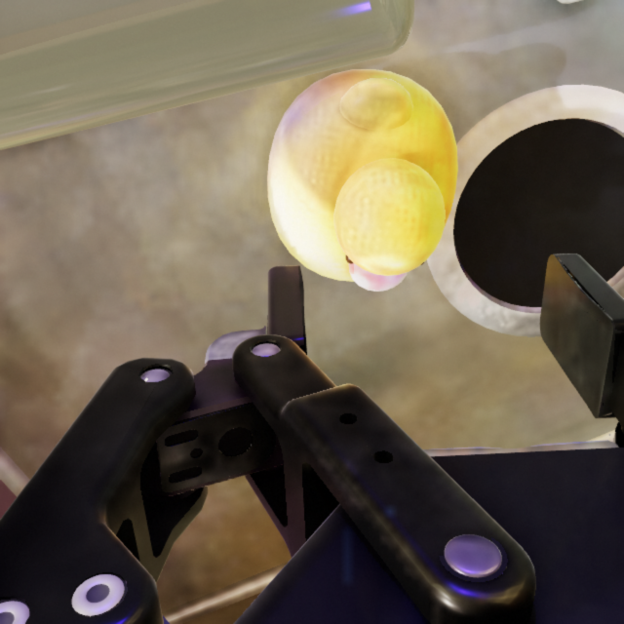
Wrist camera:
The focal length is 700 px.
In gripper coordinates, how is the surface at (157, 156) offset from the fingertips? No need to be exact.
Left by 8 cm; up by 1 cm; forward by 11 cm.
In gripper coordinates, how is the surface at (462, 68) offset from the fingertips? No need to be exact.
Right by 3 cm; up by 4 cm; forward by 11 cm.
What lateral offset do the fingertips have to make up to be aligned with the surface at (498, 184)? No need to be exact.
Right by 6 cm.
